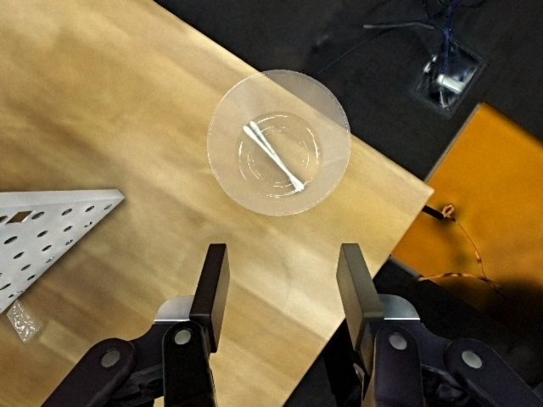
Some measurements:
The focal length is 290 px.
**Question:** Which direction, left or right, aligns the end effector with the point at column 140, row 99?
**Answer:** Left

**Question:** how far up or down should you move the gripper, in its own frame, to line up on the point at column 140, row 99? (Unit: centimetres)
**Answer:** Up by 3.2 centimetres

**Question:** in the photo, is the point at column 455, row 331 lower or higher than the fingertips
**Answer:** Lower

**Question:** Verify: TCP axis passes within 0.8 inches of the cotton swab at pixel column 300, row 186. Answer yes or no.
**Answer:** No

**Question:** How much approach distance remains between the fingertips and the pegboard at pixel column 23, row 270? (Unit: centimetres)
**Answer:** 8.0 centimetres

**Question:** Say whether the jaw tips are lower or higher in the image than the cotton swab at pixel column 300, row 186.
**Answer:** Lower

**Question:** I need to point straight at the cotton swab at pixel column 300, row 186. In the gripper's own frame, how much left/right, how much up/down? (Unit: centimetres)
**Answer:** Right by 2.1 centimetres, down by 3.1 centimetres

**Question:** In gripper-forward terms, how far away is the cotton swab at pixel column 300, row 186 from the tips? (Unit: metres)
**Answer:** 0.130 metres

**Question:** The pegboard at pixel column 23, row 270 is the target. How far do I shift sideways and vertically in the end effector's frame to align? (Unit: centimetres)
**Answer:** Left by 21.6 centimetres, down by 8.7 centimetres

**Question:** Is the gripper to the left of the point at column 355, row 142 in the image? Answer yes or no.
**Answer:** Yes

